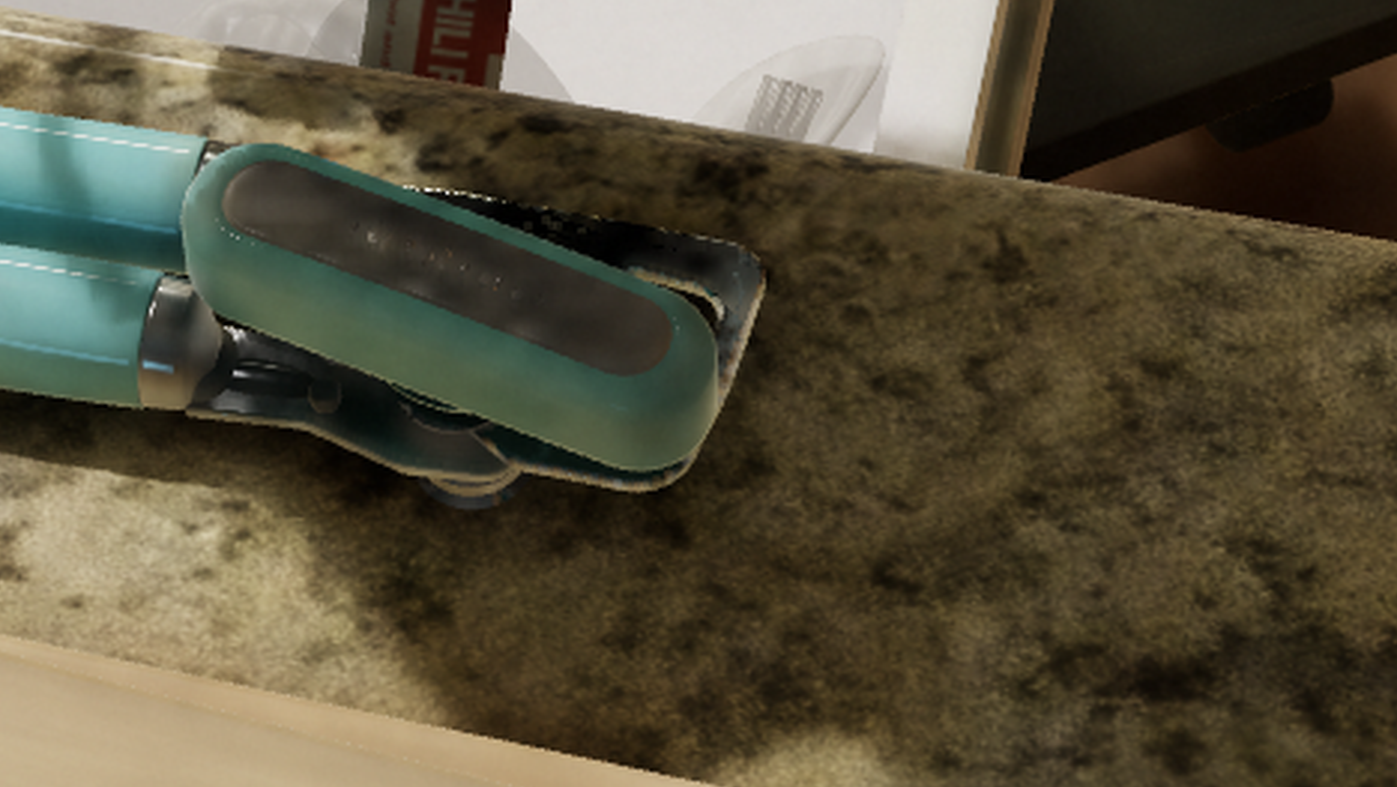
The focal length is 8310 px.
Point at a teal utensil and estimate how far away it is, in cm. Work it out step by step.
Position in the image: (16, 225)
Opposite edges: (65, 397), (124, 125)
Apparent span = sqrt((124 - 65)^2 + (397 - 125)^2) = 278 px
Actual span: about 4.7 cm
Distance = focal length * actual span / apparent span = 8310 * 4.7 / 278 = 140.5 cm
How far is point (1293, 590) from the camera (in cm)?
131.4
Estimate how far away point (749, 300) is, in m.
1.328
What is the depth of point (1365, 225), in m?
2.397
